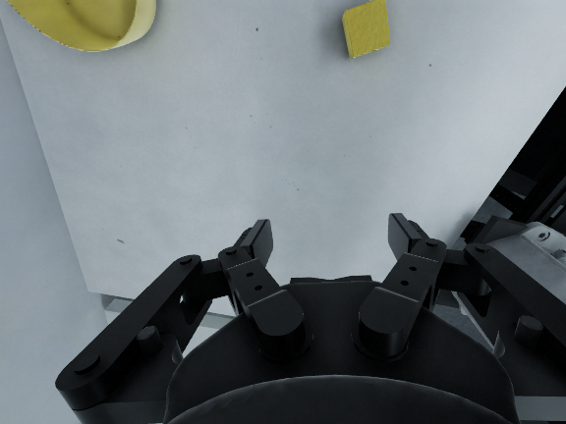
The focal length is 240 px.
Query: How far does the camera sit from the spot at [88, 127]? Round it.
Result: approximately 33cm
Query: What's the distance to the spot at [487, 281] from the camera position? Round it.
Result: approximately 7cm
Query: The spot at [80, 203] and the spot at [252, 353]: which one is nearer to the camera?
Result: the spot at [252, 353]
Query: How far from the camera would you say the spot at [482, 298] is? Round it.
Result: approximately 9cm
Query: Find the real distance, not the image one, between the spot at [482, 298] and the spot at [252, 353]. Round it.
Result: approximately 9cm
Query: From this vantage point, how far off is the spot at [274, 272]? Round it.
Result: approximately 41cm
